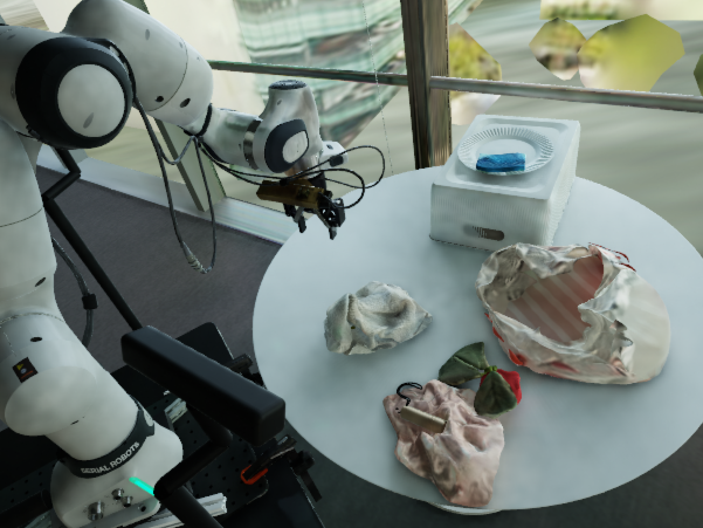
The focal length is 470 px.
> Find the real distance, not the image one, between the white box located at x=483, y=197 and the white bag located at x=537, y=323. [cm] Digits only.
30.1
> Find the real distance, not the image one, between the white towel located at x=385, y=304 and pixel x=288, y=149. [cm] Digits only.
36.9
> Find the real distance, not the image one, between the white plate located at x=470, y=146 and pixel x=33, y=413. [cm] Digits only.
105.1
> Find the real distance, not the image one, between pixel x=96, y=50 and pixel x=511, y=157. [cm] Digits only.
90.7
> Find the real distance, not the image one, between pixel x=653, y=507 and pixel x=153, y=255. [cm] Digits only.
246.5
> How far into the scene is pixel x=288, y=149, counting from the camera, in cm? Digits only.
82.7
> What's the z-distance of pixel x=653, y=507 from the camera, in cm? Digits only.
135.6
